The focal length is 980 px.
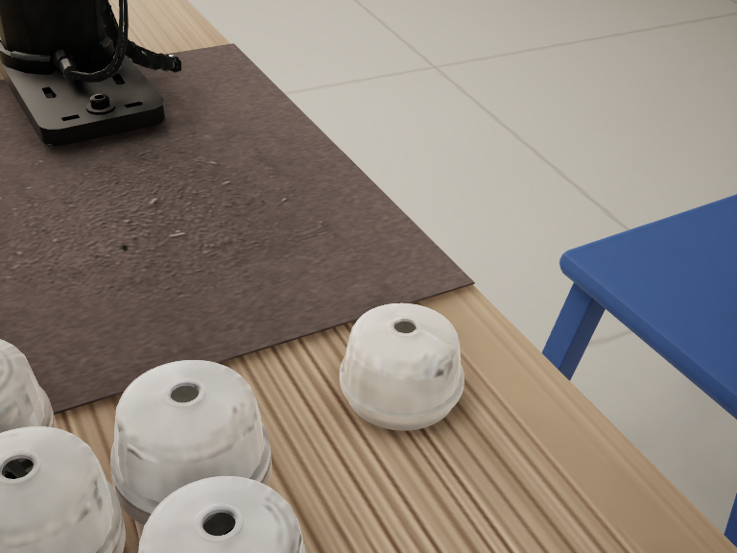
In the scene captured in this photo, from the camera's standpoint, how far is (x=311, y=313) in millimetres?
426

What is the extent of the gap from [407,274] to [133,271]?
124 mm

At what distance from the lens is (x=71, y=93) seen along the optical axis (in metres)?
0.555

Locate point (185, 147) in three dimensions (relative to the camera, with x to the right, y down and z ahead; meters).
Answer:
(-0.100, -0.071, 0.539)

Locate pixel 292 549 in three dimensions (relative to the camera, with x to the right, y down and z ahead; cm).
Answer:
(-2.0, 7.0, 25.4)

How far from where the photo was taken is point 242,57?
24.98 inches

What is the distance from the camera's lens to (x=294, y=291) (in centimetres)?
43.8

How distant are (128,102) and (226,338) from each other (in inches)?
7.84

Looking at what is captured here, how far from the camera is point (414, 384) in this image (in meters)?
0.362

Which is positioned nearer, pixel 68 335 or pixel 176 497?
pixel 176 497

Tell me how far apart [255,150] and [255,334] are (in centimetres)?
15.7

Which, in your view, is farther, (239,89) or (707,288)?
(707,288)

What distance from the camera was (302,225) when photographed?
1.578ft

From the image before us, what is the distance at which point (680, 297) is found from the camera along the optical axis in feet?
2.821

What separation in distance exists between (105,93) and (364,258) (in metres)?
0.200

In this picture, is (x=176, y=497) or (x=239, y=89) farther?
(x=239, y=89)

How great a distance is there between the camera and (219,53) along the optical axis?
0.638 m
